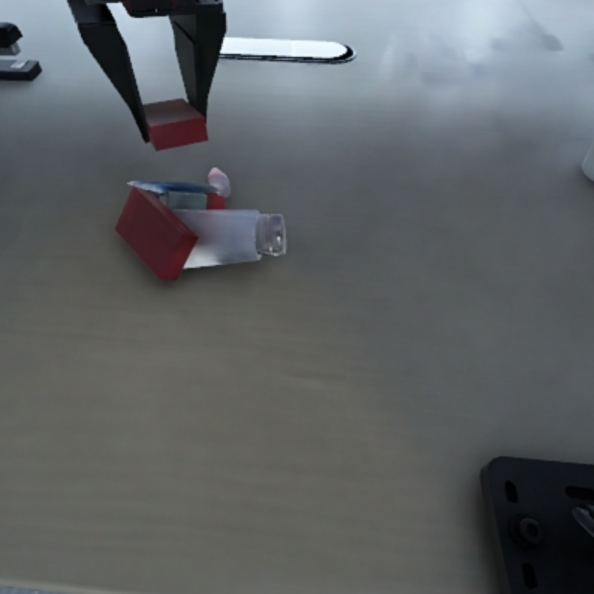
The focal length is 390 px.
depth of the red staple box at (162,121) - 28.5 centimeters
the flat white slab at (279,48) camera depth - 54.6 centimeters
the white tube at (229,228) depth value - 28.5 centimeters
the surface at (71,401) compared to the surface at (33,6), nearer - the surface at (71,401)
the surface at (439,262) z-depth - 31.3 centimeters
